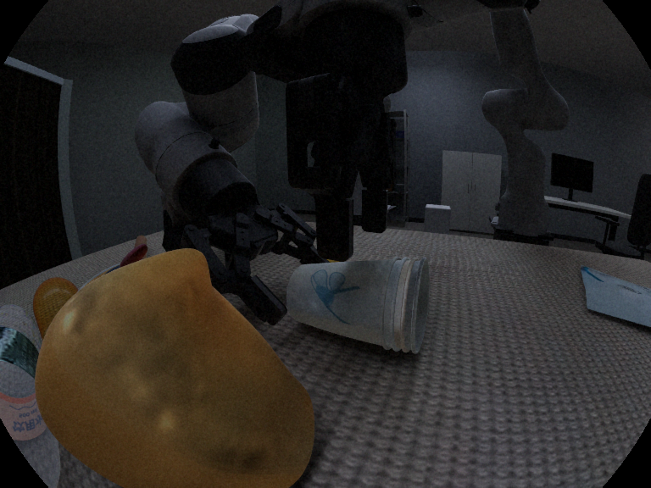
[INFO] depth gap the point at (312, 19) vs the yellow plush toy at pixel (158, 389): 8.0 centimeters
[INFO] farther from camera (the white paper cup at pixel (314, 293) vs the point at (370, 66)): The white paper cup at pixel (314, 293)
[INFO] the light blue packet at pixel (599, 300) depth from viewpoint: 17.8 centimeters
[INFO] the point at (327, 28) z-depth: 12.0 centimeters
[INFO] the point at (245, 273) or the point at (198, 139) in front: The point at (245, 273)
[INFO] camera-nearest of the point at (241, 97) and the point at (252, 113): The point at (241, 97)
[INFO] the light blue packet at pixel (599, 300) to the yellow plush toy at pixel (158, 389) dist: 40.7 centimeters
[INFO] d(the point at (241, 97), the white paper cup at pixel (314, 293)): 23.9 centimeters
